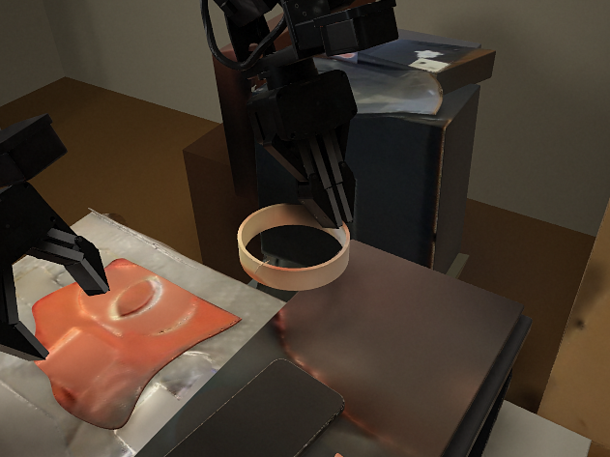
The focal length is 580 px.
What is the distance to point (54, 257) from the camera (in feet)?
1.661

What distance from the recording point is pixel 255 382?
1.540ft

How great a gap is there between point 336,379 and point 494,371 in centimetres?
13.9

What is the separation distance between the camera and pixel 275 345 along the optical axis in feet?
1.676

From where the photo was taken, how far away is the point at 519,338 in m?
0.532

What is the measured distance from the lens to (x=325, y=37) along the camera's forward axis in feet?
1.396

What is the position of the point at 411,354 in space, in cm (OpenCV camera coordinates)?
(9.1, 10.8, 50.1)

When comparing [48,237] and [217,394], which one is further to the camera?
[48,237]

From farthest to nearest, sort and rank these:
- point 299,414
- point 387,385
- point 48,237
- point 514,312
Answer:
point 514,312 → point 48,237 → point 387,385 → point 299,414

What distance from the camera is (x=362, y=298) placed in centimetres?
55.7

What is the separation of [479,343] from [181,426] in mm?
260

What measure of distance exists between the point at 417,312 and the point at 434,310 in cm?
1.7

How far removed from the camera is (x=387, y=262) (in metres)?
0.598

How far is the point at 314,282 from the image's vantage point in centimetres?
49.8

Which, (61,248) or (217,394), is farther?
(61,248)

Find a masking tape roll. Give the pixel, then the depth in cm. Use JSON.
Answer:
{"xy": [334, 268], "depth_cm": 50.2}

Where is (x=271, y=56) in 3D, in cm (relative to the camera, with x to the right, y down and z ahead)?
(-2.8, -14.5, 49.2)

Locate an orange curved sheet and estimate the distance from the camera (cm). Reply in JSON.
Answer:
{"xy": [143, 313], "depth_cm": 73.1}

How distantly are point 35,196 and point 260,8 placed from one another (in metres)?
0.243
